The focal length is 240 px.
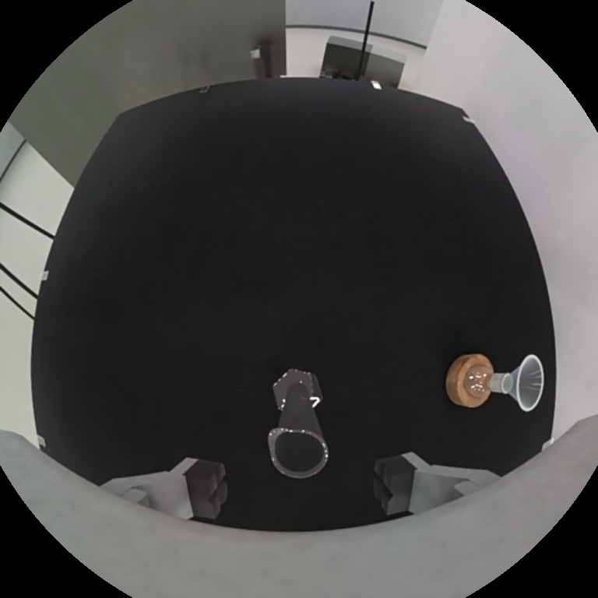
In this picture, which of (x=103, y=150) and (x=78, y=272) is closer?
(x=78, y=272)

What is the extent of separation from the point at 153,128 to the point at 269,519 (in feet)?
2.81

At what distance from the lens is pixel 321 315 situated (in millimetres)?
309

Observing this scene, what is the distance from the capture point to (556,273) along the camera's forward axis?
30.2 centimetres

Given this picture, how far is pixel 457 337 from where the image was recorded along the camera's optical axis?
0.30 meters

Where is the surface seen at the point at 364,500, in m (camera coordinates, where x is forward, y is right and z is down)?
(0.245, 0.095, 0.293)

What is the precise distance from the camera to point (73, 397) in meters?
0.27

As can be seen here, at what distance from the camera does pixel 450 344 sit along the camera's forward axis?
30.0 centimetres

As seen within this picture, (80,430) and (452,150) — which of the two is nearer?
(80,430)

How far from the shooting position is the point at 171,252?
329mm

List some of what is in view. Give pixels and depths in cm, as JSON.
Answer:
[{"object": "round bottom flask", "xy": [483, 380], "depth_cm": 23.2}, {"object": "clear funnel", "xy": [529, 374], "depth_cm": 17.6}, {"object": "graduated cylinder", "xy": [303, 455], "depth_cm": 11.6}]

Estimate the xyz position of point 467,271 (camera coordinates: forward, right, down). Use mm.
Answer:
(329, 287, -47)

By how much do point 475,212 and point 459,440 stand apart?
420 millimetres

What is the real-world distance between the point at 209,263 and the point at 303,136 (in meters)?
0.31

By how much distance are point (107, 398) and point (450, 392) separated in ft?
1.75

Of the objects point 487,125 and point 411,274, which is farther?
point 487,125

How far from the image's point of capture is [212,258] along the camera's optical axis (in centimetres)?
32.7

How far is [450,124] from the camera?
0.44 m
